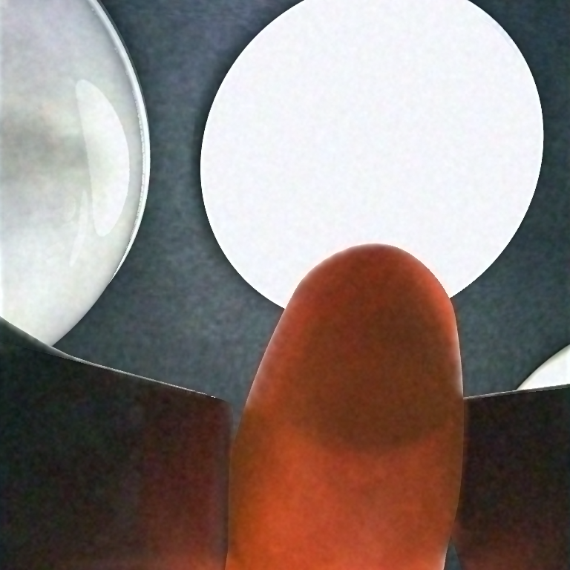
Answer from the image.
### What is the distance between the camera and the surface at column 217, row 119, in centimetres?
17.8

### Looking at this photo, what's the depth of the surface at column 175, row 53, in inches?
7.0

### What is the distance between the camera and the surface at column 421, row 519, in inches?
2.9

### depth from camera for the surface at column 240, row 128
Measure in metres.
0.182

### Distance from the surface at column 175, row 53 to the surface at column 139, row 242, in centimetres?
5.5

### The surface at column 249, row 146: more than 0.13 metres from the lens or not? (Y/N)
Y

